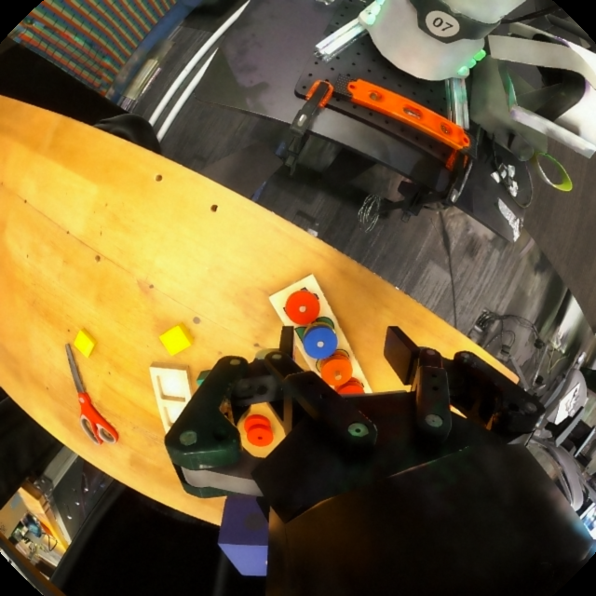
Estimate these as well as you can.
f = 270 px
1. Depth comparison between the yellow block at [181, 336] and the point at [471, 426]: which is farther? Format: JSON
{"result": "yellow block at [181, 336]"}
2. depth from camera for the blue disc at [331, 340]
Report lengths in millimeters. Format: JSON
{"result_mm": 281}
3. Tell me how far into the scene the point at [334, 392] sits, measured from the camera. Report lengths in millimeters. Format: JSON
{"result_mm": 86}
